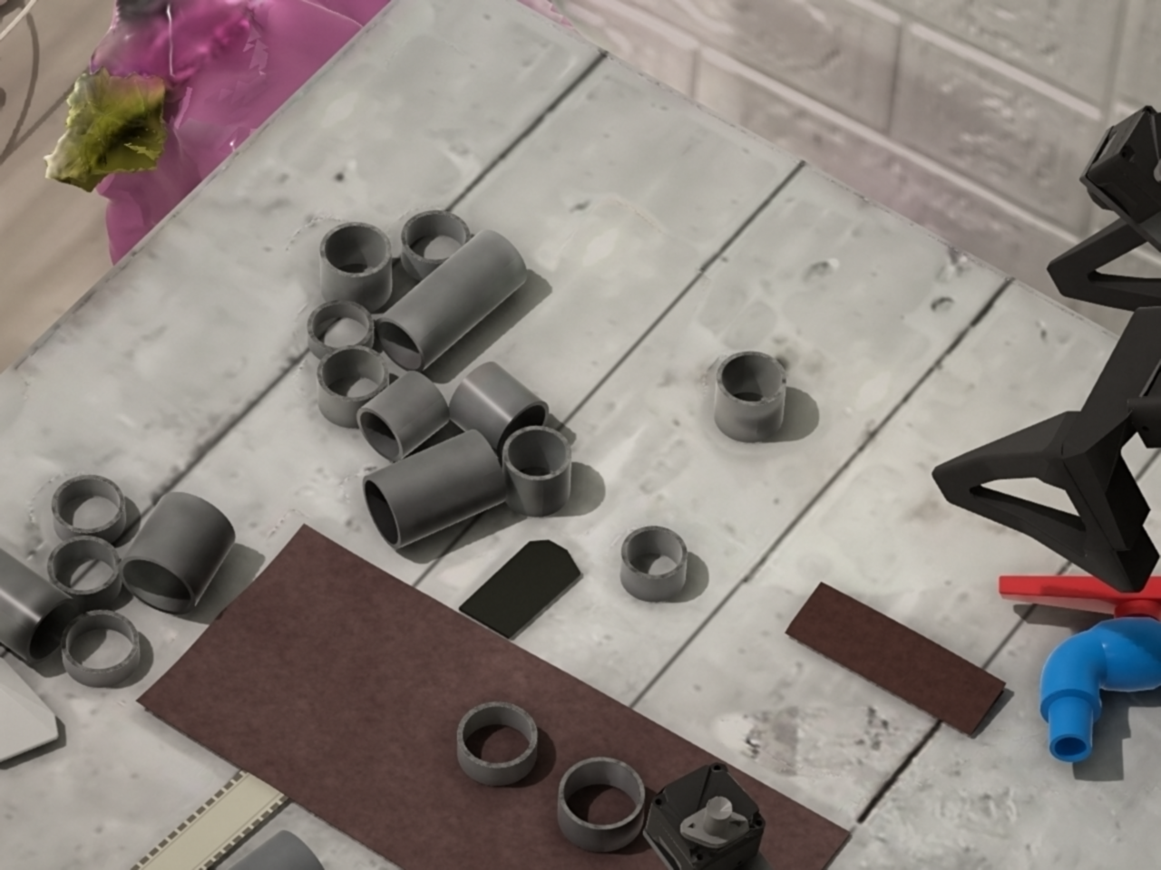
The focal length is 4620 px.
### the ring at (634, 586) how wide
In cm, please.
2 cm

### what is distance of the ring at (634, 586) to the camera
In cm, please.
162 cm

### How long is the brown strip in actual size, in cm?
8 cm

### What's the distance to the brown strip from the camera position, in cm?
161 cm

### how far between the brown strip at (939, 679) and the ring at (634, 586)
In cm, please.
11 cm

